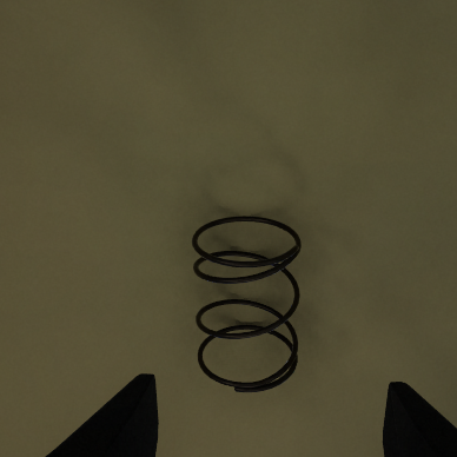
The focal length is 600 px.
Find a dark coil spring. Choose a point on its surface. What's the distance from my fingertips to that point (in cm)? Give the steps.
Where the fingertips would meet: at (270, 403), depth ≈ 11.2 cm
Dark coil spring: at (293, 356), depth ≈ 16.3 cm
Ahead = object depth - fingertip depth = 16.3 - 11.2 = 5.1 cm
Right of the fingertips ≈ 0.9 cm
Down from the fingertips ≈ 0.5 cm
Straight-line distance = √(ahead² + right² + down²) = √(5.1² + 0.9² + 0.5²) = 5.2 cm
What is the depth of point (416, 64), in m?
0.150
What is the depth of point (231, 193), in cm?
16.6
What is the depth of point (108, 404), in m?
0.095
